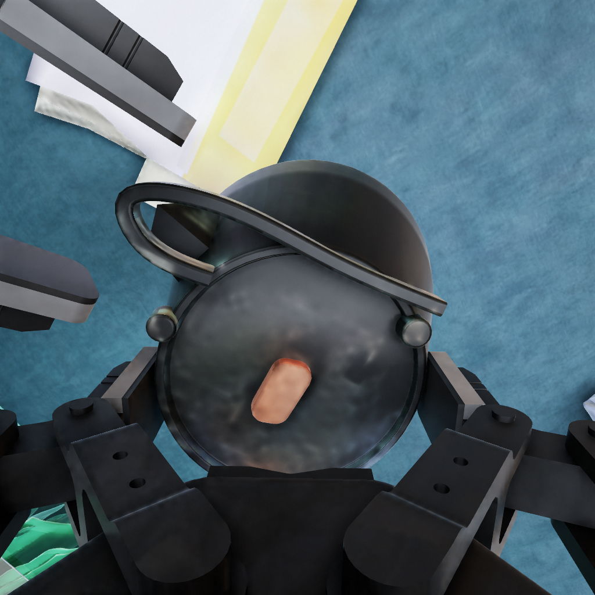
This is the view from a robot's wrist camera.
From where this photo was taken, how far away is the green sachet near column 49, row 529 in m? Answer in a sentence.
Seen from the camera, the green sachet near column 49, row 529 lies at a depth of 0.301 m.
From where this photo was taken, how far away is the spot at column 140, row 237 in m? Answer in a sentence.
Seen from the camera, the spot at column 140, row 237 lies at a depth of 0.113 m.
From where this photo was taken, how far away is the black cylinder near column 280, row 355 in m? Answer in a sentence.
Seen from the camera, the black cylinder near column 280, row 355 lies at a depth of 0.134 m.
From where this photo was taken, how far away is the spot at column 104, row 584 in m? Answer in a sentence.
Seen from the camera, the spot at column 104, row 584 lies at a depth of 0.063 m.
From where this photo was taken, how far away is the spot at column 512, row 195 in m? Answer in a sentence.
Seen from the camera, the spot at column 512, row 195 lies at a depth of 0.334 m.
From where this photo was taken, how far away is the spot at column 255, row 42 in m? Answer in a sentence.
Seen from the camera, the spot at column 255, row 42 lies at a depth of 0.283 m.
